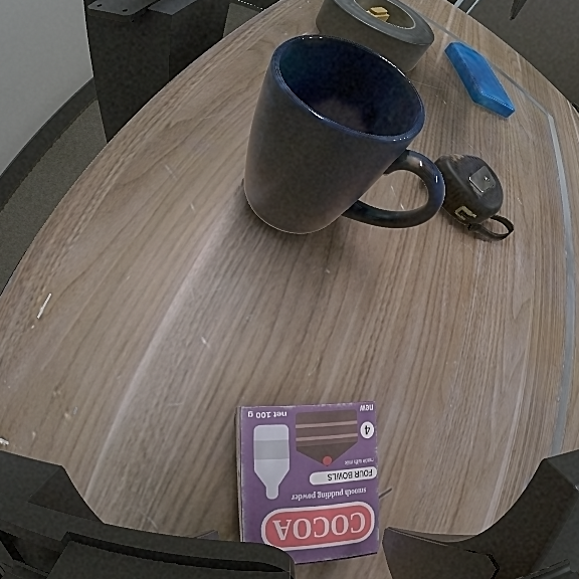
[INFO] the dark blue cup at (x=293, y=167) observed depth: 16 centimetres
[INFO] range to pixel (x=1, y=426): 15 centimetres
[INFO] the black tape measure at (x=469, y=204) depth estimate: 26 centimetres
[INFO] camera proximity the blue block at (x=481, y=76) vs the purple package at (x=300, y=452): the purple package
[INFO] range to pixel (x=243, y=139): 25 centimetres
[INFO] pixel (x=410, y=23) z-depth: 32 centimetres
